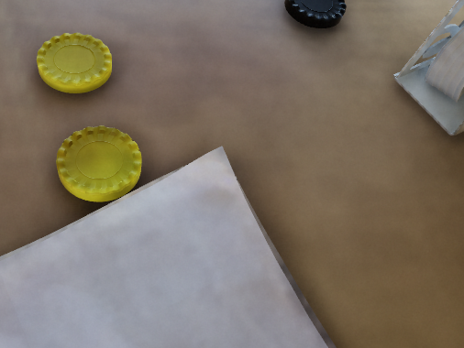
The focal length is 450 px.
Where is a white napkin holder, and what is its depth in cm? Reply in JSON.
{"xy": [412, 79], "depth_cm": 21.8}
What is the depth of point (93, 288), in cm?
13.9
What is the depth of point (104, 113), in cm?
18.8
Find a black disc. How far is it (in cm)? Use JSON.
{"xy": [300, 1], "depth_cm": 23.4}
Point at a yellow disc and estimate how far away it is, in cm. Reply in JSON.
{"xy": [88, 174], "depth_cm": 16.6}
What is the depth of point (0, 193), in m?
0.163
